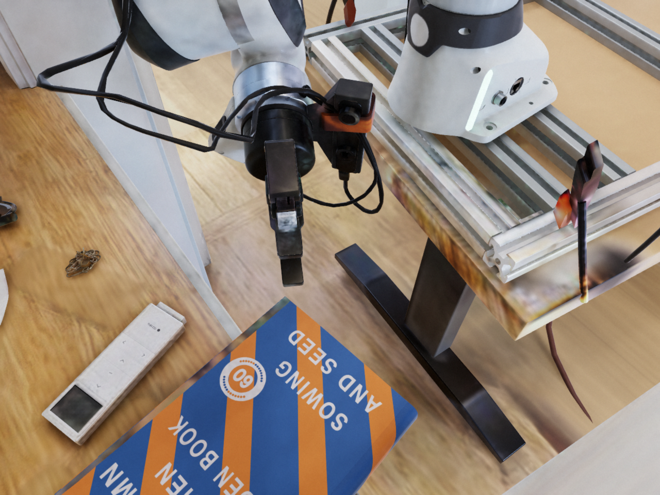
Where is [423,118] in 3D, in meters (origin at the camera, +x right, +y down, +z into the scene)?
(0.113, -0.156, 0.592)

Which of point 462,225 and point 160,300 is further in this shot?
point 462,225

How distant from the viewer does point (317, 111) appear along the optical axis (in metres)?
0.515

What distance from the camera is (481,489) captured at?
1.066 meters

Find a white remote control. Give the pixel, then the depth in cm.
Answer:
(77, 416), 41.1 cm

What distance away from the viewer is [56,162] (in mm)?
611

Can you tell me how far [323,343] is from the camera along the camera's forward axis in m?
0.435

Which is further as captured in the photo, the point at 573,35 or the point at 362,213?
the point at 362,213

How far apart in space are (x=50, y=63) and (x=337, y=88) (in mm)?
456

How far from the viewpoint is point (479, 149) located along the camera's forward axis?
2.028ft

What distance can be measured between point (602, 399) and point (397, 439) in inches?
40.16

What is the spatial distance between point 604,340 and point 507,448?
463 millimetres

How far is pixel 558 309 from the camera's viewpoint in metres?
0.521

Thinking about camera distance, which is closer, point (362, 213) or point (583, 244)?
point (583, 244)

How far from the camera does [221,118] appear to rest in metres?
0.555

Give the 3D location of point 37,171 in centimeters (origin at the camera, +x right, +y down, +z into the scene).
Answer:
(-35.8, -9.3, 60.1)

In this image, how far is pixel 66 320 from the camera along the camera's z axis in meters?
0.480
